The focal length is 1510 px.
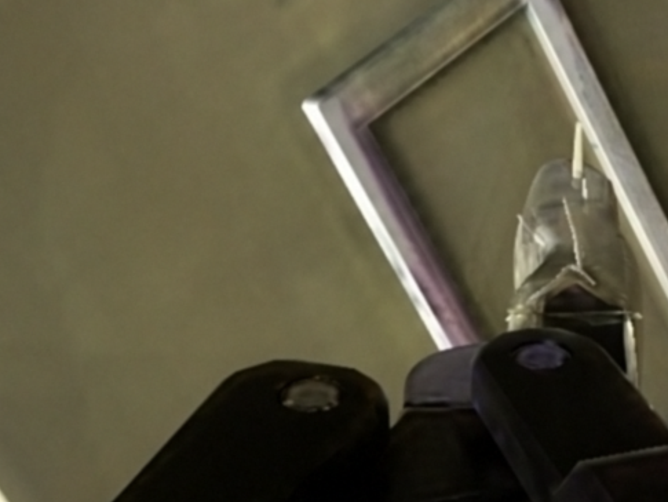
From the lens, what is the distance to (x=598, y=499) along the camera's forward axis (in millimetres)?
97

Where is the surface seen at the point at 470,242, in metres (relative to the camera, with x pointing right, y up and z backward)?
(0.021, 0.001, -0.229)

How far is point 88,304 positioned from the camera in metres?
0.191

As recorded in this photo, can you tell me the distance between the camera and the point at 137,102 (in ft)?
0.647

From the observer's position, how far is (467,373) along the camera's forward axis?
133 millimetres

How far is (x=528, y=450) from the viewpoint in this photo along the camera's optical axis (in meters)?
0.110

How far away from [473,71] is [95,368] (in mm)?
78

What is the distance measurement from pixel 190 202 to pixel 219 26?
0.95 inches

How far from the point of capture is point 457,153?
229 millimetres

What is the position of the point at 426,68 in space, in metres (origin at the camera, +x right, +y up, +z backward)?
(0.014, 0.027, -0.224)

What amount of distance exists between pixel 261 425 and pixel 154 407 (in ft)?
0.268

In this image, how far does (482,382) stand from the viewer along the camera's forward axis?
12.0 cm

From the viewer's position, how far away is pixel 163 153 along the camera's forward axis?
7.83 inches

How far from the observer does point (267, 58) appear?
0.688 ft

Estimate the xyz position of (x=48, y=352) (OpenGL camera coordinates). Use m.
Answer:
(-0.034, -0.012, -0.187)
